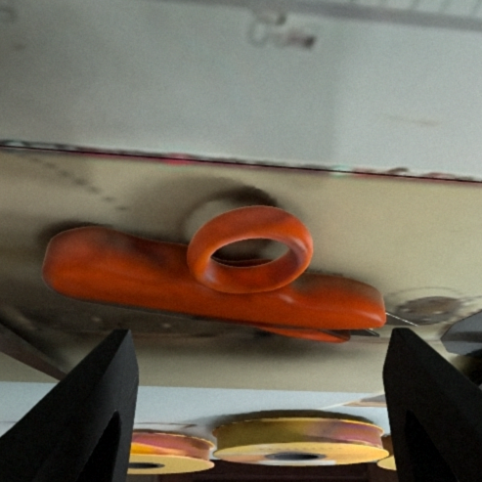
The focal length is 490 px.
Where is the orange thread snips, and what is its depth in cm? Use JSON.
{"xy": [202, 297], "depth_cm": 14.0}
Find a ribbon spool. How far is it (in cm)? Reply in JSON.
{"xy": [167, 453], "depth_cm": 35.4}
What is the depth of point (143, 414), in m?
0.316
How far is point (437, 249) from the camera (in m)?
0.143
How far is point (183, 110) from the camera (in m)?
0.099
